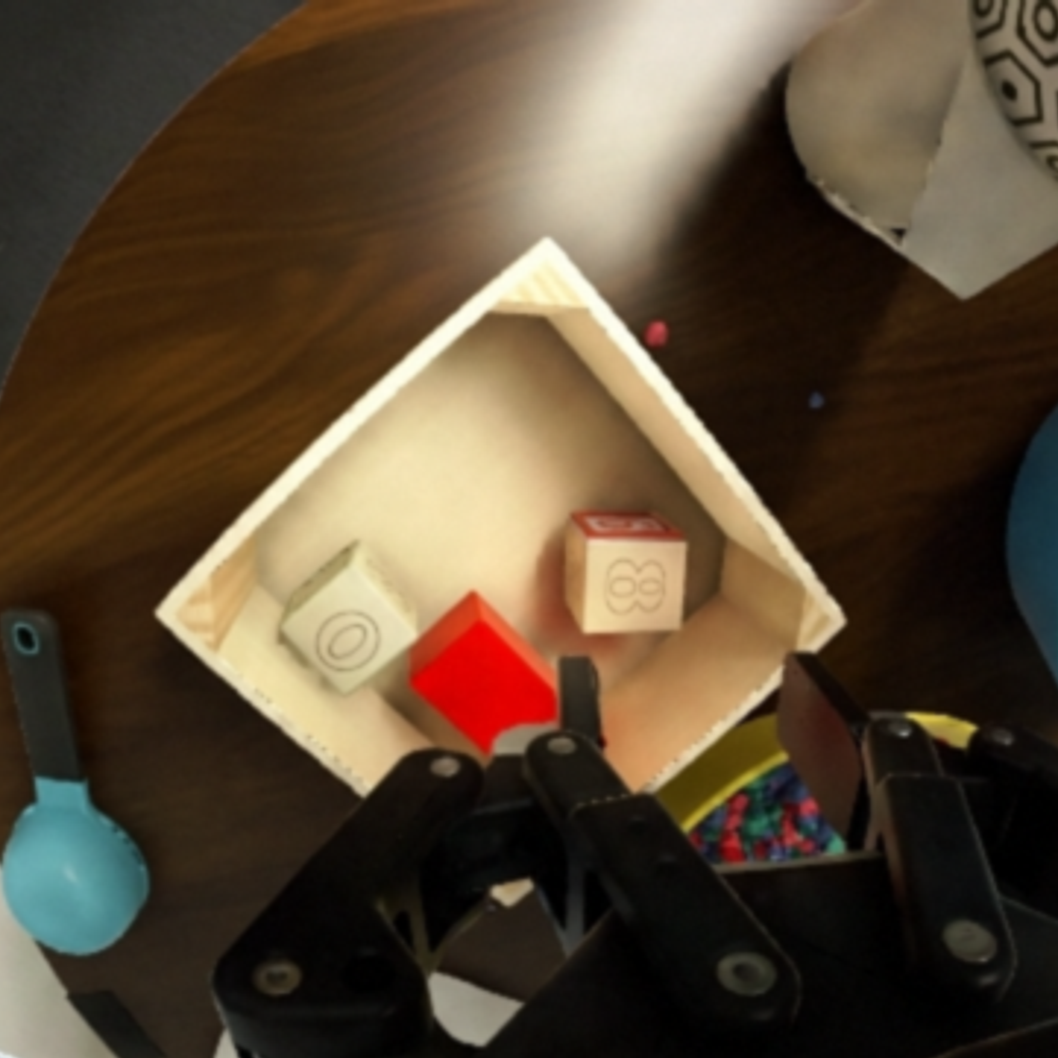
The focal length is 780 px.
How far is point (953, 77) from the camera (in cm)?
14.3
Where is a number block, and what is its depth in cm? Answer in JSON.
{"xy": [622, 578], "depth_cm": 22.4}
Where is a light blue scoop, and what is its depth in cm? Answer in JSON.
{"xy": [95, 871], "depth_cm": 22.5}
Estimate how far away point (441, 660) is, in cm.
22.2
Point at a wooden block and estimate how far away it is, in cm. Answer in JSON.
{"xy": [344, 596], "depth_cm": 21.0}
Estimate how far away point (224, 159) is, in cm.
19.6
